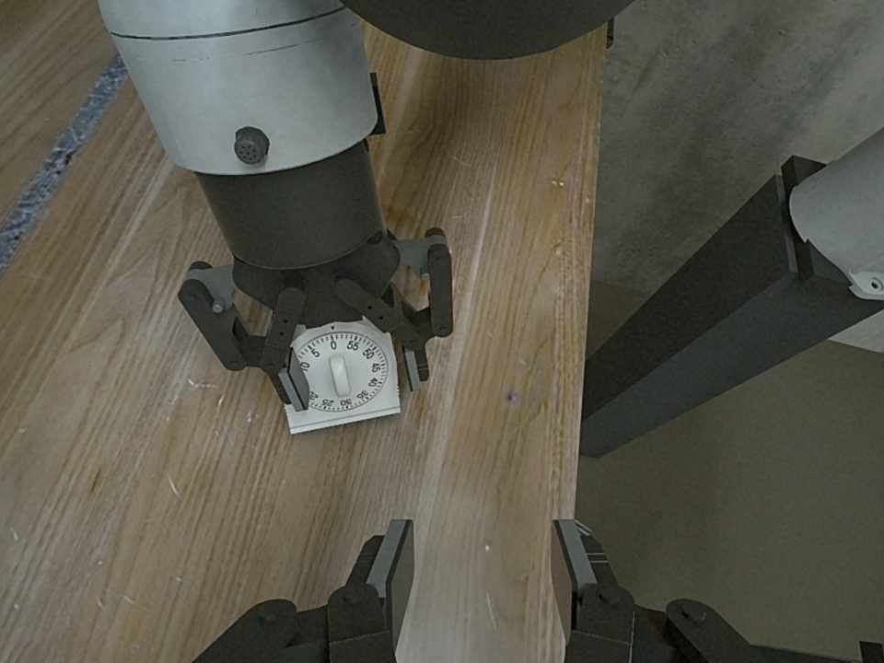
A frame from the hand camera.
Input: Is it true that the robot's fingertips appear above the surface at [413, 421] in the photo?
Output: nope
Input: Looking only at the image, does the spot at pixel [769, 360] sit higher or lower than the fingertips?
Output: higher
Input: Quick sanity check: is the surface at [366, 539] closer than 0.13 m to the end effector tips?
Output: nope
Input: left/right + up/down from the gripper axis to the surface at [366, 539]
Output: left 3.2 in and down 3.9 in
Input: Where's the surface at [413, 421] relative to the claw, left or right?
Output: left
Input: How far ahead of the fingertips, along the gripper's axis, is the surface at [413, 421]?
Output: around 9.3 in
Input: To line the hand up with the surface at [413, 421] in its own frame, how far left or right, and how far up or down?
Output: left 2.2 in and down 1.2 in
